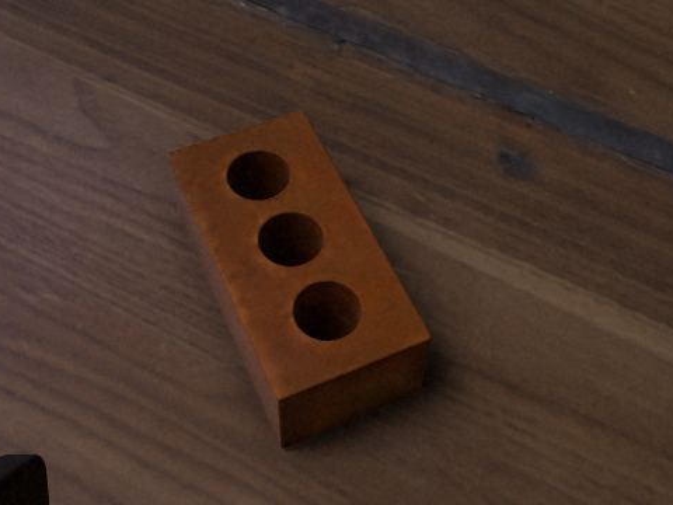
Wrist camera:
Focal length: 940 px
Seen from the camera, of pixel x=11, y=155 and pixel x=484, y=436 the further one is pixel x=11, y=155.
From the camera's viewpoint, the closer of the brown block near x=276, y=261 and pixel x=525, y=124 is the brown block near x=276, y=261.
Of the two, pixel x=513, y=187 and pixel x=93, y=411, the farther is pixel x=513, y=187.
